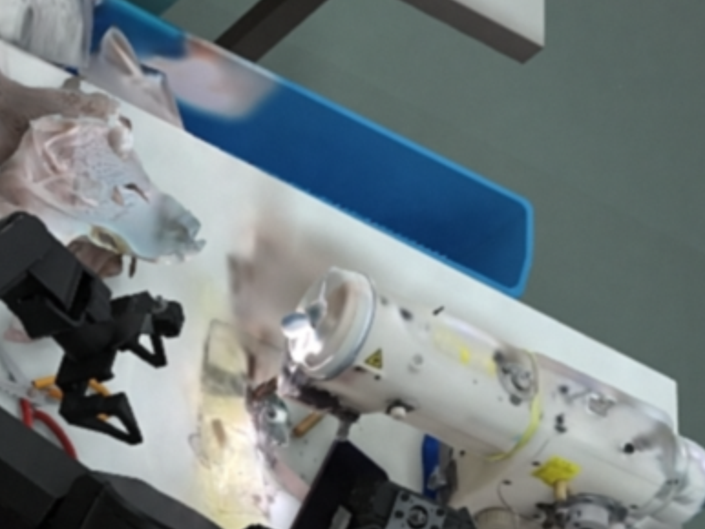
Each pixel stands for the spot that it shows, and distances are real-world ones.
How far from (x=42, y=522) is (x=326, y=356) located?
67.8cm

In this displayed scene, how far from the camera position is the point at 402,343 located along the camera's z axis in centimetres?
293.0

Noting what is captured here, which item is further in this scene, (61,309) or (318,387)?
(318,387)

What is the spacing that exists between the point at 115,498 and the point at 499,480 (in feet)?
2.987

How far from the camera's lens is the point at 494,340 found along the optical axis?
9.928 ft

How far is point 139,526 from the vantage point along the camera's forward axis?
221.6cm

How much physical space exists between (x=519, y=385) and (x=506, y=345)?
0.055 meters

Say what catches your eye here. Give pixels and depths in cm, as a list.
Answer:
- crumpled pinkish fabric [68,199]: 295.3 cm
- white sewing machine [517,469]: 305.3 cm

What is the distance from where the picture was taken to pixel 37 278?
104.63 inches

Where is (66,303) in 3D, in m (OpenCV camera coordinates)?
(-0.271, 0.037, 2.682)

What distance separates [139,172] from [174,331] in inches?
15.29

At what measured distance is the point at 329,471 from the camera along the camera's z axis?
10.170 ft

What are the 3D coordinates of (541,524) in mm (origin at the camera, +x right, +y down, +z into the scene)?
(210, 289, 3144)

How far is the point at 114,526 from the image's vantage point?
2.225m

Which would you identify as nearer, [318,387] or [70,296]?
[70,296]

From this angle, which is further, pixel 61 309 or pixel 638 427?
pixel 638 427

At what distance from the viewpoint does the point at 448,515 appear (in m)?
2.370

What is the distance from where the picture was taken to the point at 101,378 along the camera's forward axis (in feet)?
8.895
